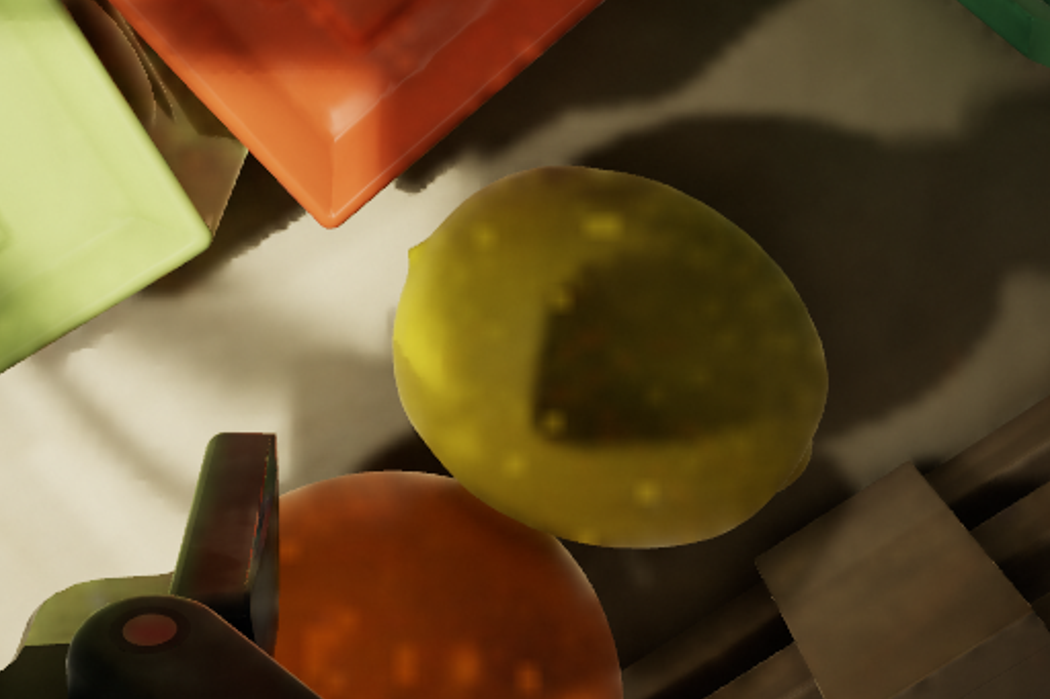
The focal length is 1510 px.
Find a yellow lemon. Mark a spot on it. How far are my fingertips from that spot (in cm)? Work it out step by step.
Where the fingertips would meet: at (654, 472), depth ~ 16.9 cm
Yellow lemon: at (667, 337), depth ~ 19.1 cm
Forward = object depth - fingertip depth = 19.1 - 16.9 = 2.2 cm
Right of the fingertips ~ 0.6 cm
Down from the fingertips ~ -1.3 cm
Distance = sqrt(forward**2 + right**2 + down**2) = sqrt(2.2**2 + 0.6**2 + (-1.3)**2) = 2.6 cm
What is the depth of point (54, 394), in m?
0.250
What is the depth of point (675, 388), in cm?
19.1
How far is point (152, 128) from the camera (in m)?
0.207
